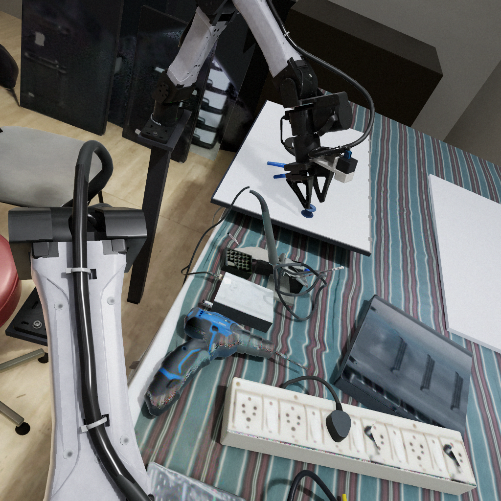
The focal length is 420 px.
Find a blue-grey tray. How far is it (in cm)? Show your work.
Location: (386, 346)
Edge pixels: (350, 342), (468, 392)
Apparent size = √((468 − 350)² + (392 − 342)²) = 128 px
Physical size ≈ 24.2 cm
Depth = focal length × physical size / apparent size = 420 × 24.2 / 128 = 79.4 cm
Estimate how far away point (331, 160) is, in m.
0.857
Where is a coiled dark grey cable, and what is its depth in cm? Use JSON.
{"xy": [278, 292], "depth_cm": 74.6}
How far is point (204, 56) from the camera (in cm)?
98.0
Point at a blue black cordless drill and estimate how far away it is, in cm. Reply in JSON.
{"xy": [221, 331], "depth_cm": 68.9}
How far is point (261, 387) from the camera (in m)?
0.640
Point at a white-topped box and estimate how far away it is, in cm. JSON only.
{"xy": [238, 306], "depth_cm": 75.1}
